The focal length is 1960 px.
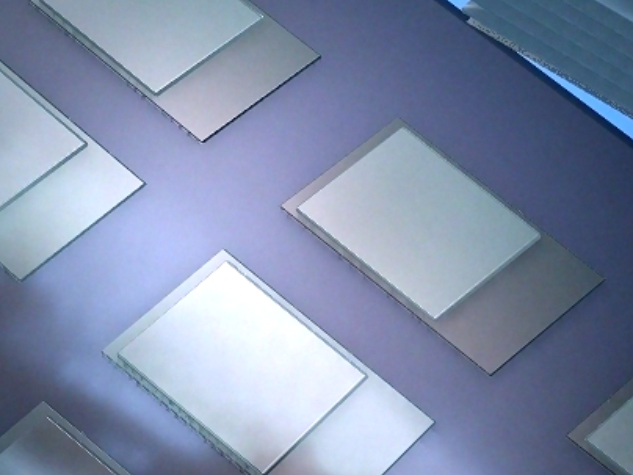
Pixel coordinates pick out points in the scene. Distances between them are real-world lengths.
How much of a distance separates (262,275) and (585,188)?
0.10 m

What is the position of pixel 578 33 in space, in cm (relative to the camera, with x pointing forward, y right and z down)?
(45.8, 6.2, -4.8)

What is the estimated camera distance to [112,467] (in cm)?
54.4

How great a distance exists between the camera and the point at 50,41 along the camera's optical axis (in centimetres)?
63.8

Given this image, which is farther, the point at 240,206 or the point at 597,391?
the point at 240,206

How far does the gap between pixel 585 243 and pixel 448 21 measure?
0.10 m

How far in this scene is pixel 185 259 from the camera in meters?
0.58

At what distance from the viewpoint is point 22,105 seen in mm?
618

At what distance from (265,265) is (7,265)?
77 millimetres

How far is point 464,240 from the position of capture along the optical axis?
57.9 cm

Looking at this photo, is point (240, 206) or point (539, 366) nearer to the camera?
point (539, 366)

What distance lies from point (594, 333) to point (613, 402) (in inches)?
0.95

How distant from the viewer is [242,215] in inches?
23.35

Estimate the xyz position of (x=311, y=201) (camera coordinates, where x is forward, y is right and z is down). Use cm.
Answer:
(59.0, -0.2, -1.1)

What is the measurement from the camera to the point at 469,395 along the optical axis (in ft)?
1.81

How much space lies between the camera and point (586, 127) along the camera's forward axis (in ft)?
1.98
